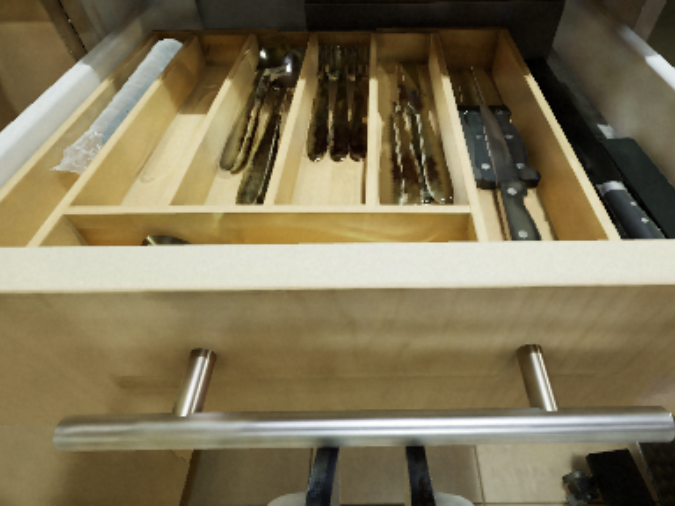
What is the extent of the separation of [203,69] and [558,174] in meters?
0.356

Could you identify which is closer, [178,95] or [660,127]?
[660,127]

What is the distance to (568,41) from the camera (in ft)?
1.369

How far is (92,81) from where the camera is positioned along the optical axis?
0.340 meters

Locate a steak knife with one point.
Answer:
[471,104]

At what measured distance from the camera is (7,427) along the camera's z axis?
401 millimetres

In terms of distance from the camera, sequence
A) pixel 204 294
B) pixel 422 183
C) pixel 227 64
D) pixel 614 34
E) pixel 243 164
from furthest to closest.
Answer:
pixel 227 64 > pixel 614 34 > pixel 243 164 > pixel 422 183 > pixel 204 294

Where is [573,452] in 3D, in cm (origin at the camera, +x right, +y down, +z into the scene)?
(50.2, 42.4, 79.7)

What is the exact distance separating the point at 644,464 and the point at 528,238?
866 mm

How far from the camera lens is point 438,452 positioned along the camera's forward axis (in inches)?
32.54

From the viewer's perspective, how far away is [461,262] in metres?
0.126

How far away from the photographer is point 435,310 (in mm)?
131

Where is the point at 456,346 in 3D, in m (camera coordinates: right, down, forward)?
(0.046, 0.036, 0.149)

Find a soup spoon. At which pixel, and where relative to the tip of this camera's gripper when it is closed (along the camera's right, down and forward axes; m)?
[245, 194], offset (-0.075, -0.118, 0.137)

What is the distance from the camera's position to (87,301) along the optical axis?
0.442ft

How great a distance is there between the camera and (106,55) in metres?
0.357

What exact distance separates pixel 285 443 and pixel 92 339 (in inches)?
3.20

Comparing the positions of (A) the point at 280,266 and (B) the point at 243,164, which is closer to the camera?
(A) the point at 280,266

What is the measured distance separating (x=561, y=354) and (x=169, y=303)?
146 millimetres
